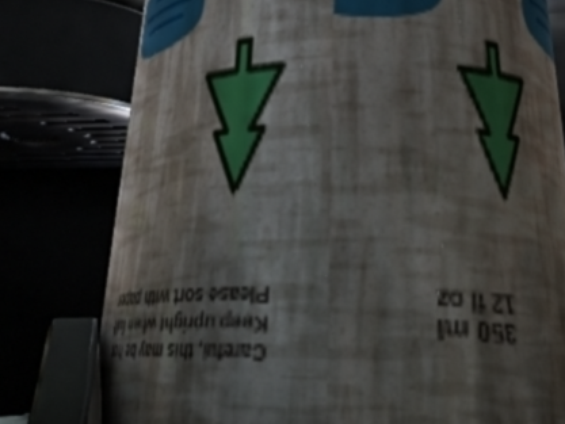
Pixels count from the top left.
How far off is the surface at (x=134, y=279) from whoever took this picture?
14.3 centimeters
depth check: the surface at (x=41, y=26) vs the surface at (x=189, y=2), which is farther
the surface at (x=41, y=26)
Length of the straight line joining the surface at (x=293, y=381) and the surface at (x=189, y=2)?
5.6 centimeters
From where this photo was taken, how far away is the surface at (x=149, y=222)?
14.3 centimeters
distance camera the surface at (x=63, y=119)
37.4 centimeters
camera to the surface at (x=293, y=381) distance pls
12.6 centimeters
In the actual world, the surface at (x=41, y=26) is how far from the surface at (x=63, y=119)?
3.8 centimeters
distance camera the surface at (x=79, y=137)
40.2 centimeters
